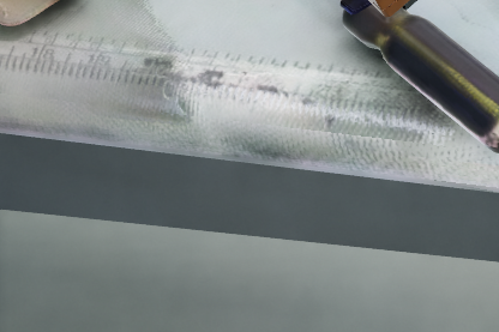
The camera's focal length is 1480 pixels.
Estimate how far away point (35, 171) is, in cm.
130.5
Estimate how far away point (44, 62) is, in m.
0.706
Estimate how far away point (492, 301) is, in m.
1.581
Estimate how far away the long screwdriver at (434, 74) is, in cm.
67.9
